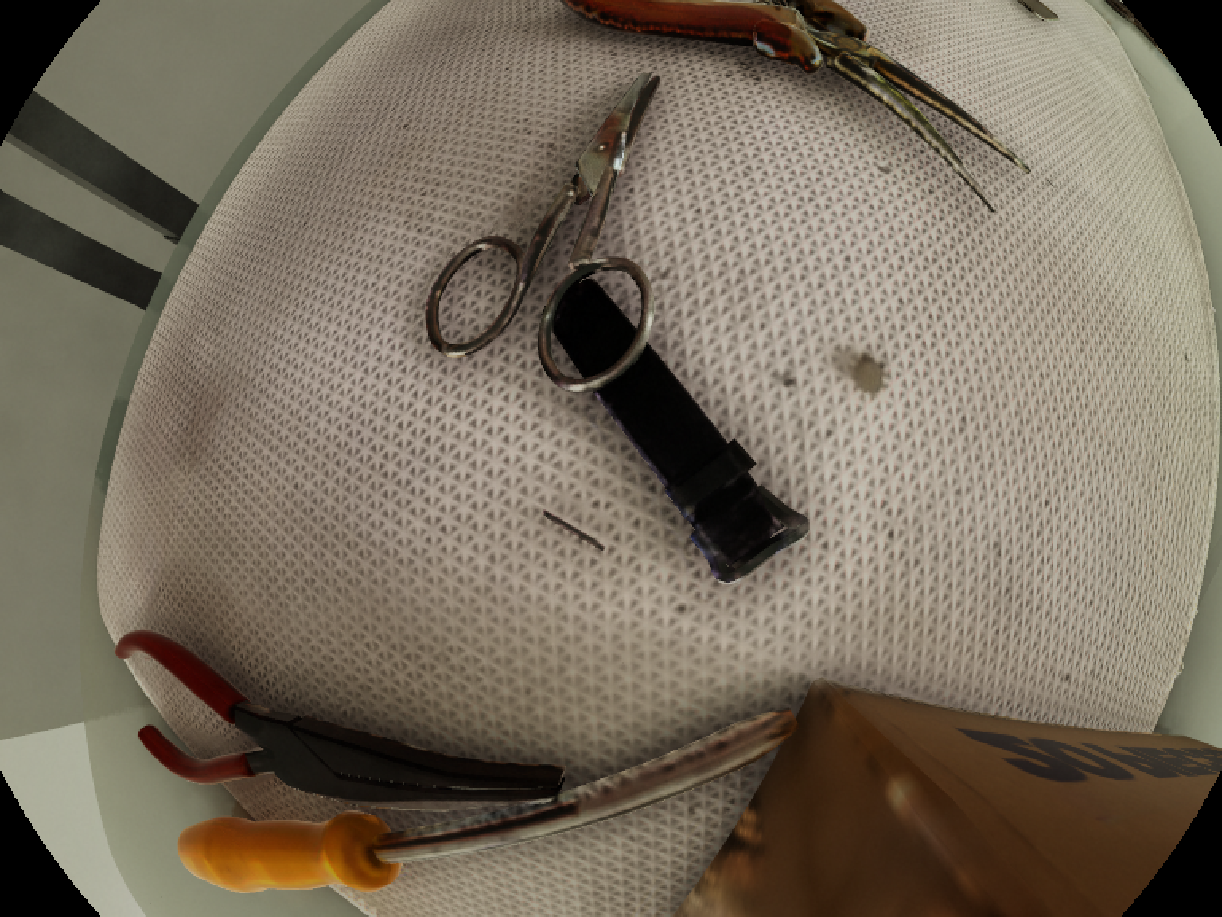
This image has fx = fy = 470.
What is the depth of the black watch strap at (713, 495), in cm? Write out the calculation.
Real span ≈ 4.0 cm
Opposite edges: (611, 383), (770, 558)
Span in the image = √((770 − 611)² + (558 − 383)²) = 236 px
Distance from the camera = focal length × real span / span in the image = 470 × 4.0 / 236 = 8.0 cm
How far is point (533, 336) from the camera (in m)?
0.091
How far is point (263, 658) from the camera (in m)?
0.091
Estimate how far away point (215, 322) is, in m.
0.108
